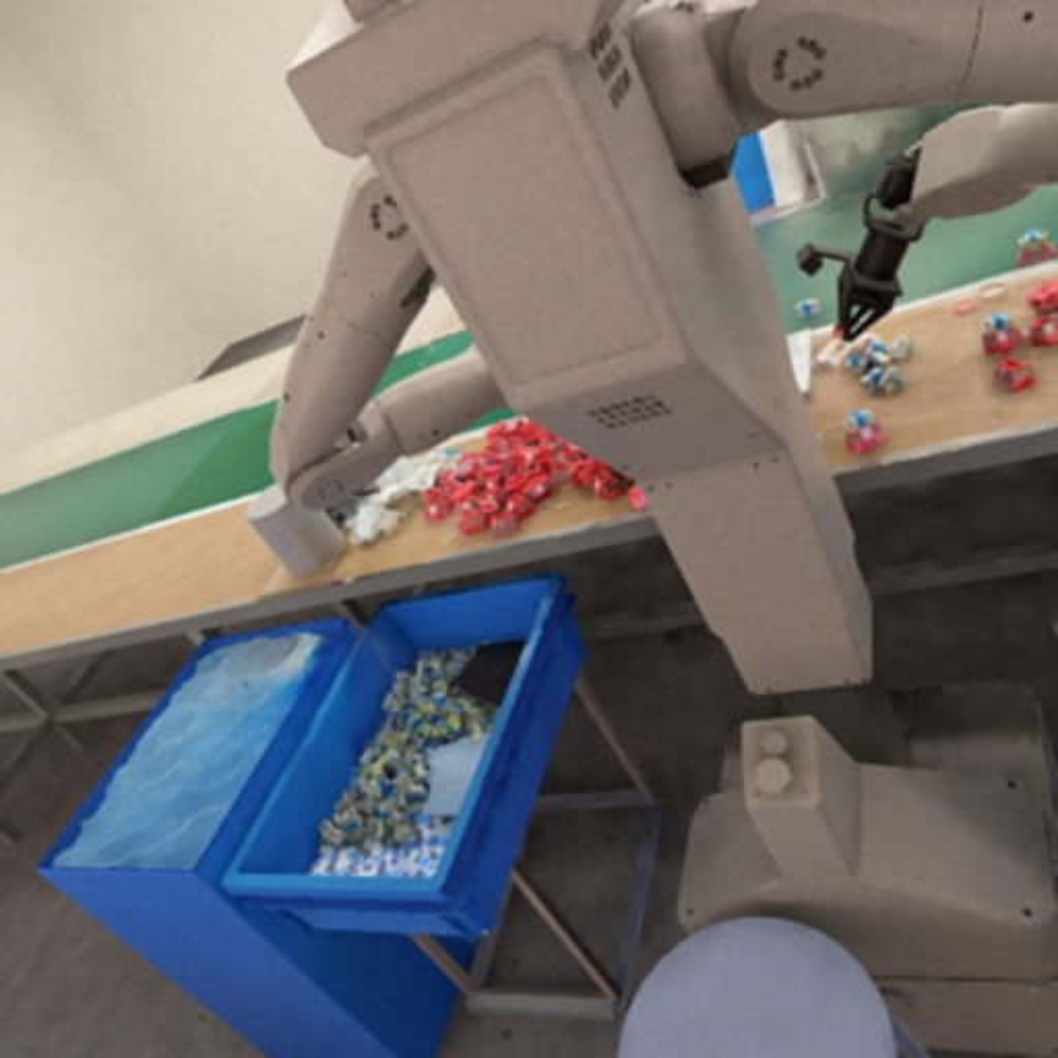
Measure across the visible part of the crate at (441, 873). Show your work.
Physical size ≈ 60.0 cm
Opposite edges: (351, 929), (465, 586)
Apparent size = √((465 - 351)² + (929 - 586)²) = 361 px
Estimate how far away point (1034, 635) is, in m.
1.86
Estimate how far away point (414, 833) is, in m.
1.48
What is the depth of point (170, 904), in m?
1.50
